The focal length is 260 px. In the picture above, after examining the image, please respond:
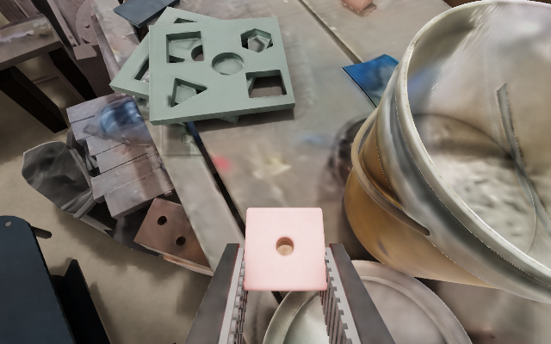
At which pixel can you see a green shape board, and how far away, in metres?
(226,92), 0.220 metres

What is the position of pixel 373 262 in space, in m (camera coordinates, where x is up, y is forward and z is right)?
(-0.061, 0.171, 0.065)

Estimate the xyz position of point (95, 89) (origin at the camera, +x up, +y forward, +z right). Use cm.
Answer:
(29.6, 92.1, -64.7)

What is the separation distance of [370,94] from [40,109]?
108.6cm

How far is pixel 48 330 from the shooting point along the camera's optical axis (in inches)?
19.14

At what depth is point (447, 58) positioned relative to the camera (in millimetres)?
136

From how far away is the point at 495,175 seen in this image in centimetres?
16.2

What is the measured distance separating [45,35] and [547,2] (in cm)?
129.8

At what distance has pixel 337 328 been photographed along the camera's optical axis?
7.3 cm

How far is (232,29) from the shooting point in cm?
25.5

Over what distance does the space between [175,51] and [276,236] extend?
22.9 centimetres

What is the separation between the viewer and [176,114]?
20.6 centimetres

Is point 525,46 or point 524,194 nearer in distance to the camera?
point 525,46

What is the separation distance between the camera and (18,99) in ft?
2.624

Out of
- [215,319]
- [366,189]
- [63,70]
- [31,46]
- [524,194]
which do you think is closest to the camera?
[215,319]

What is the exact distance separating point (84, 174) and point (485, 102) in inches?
30.67

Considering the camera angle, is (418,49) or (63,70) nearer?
(418,49)

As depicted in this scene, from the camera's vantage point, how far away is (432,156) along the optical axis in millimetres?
165

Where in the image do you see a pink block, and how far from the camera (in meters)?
(294, 264), 0.091 meters
